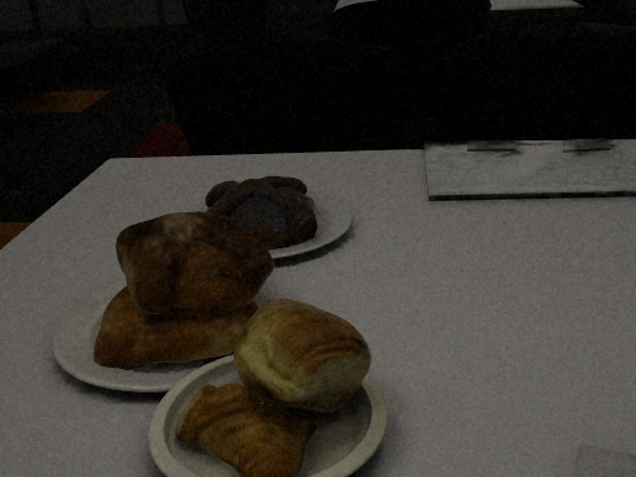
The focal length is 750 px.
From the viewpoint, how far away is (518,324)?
58.3 centimetres

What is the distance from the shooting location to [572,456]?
44.4 cm

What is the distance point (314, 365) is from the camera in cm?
42.3

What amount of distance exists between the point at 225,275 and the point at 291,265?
0.16 metres

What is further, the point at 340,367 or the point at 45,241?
the point at 45,241

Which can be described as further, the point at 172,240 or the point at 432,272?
the point at 432,272

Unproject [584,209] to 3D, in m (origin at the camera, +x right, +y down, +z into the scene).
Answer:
(0.281, -0.031, 0.787)

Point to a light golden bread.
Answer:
(308, 342)

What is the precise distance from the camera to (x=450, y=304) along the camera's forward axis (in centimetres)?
61.8

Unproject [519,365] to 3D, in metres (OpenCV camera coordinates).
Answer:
(0.144, 0.091, 0.532)

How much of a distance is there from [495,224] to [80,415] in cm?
44.9

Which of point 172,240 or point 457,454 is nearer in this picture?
point 457,454

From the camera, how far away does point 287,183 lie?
2.619 ft

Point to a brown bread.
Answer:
(204,278)

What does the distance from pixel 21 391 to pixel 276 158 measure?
54.2cm

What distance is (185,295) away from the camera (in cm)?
53.9

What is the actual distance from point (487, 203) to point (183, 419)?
47.3 cm

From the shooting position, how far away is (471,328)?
0.58m

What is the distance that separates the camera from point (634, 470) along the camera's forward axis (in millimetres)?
394
